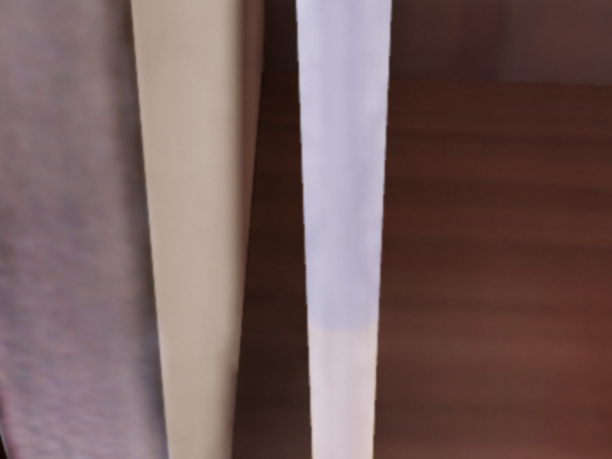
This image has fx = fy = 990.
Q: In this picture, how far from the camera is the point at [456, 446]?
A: 11.3 in
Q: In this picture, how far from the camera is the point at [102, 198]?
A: 3.2 in
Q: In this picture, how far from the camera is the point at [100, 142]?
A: 3.1 in
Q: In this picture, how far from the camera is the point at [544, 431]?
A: 11.5 in
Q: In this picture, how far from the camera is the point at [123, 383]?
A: 4.0 in
